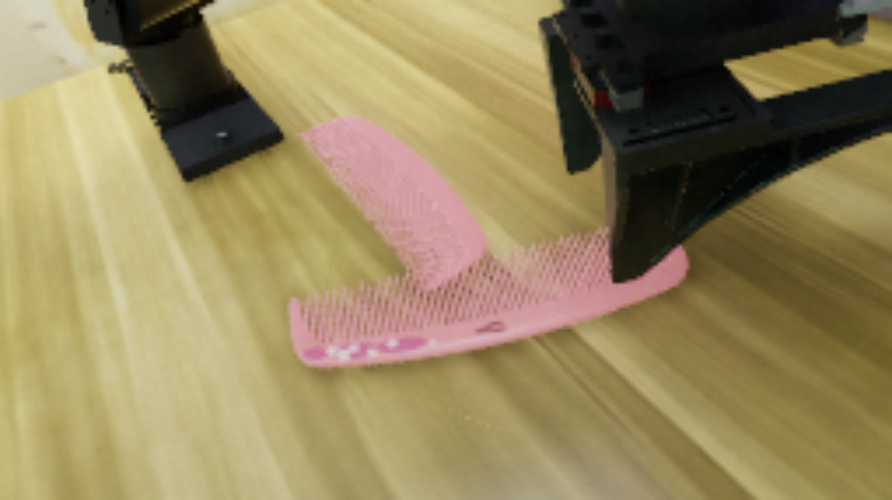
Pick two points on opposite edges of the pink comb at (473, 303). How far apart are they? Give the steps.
Actual size ≈ 19.2 cm
Edges: (294, 344), (685, 255)
Apparent size = sqrt((685 - 294)^2 + (344 - 255)^2) = 401 px
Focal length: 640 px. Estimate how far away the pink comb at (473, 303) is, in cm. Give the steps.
Distance from the camera = focal length * actual size / apparent size = 640 * 19.2 / 401 = 30.6 cm
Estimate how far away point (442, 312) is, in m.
0.305
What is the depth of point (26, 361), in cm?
33.2
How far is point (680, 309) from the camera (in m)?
0.292
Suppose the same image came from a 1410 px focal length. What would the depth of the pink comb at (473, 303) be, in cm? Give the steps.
Distance from the camera = focal length * actual size / apparent size = 1410 * 19.2 / 401 = 67.5 cm
